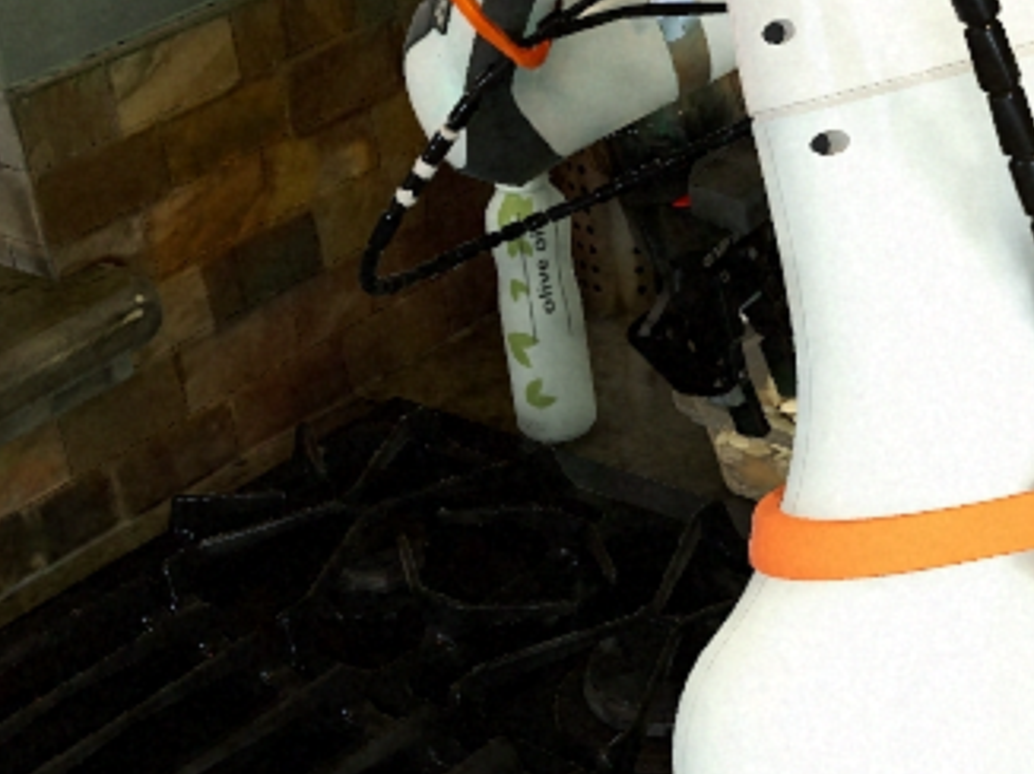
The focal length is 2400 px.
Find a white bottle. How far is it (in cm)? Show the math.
Location: (556, 366)
Opposite edges: (504, 337), (582, 326)
Size in pixels = sqrt((582 - 504)^2 + (337 - 326)^2) = 79 px
Physical size: about 5.0 cm
Distance from the camera = focal length * physical size / size in pixels = 2400 * 5.0 / 79 = 151.9 cm
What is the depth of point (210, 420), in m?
1.56
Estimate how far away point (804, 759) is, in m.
0.67
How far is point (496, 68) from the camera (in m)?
1.05
